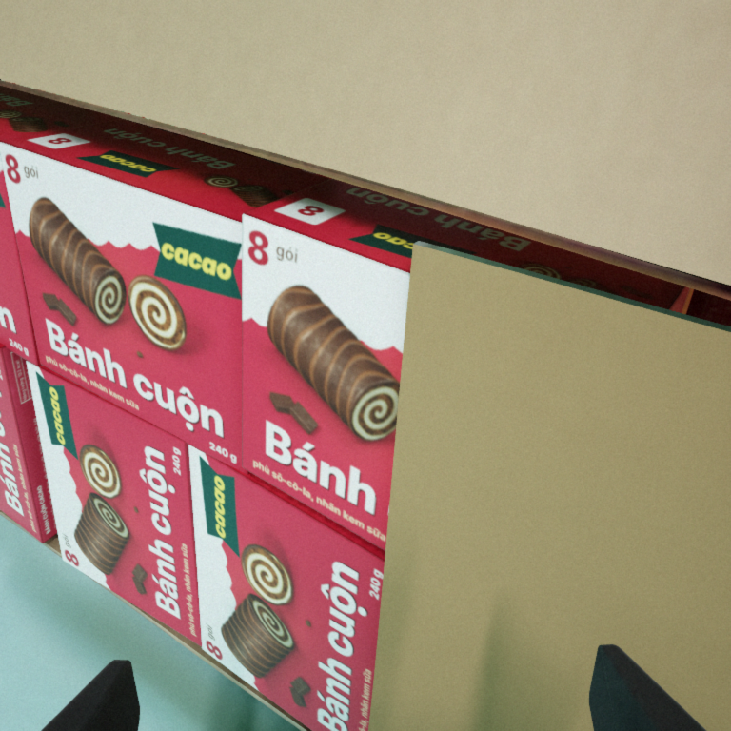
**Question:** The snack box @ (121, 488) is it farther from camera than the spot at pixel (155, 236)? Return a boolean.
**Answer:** True

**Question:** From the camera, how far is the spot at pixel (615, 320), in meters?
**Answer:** 0.172 meters

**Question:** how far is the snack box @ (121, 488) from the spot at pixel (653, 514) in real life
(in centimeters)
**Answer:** 23.1 centimeters

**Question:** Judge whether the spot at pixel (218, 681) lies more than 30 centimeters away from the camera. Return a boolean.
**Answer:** True

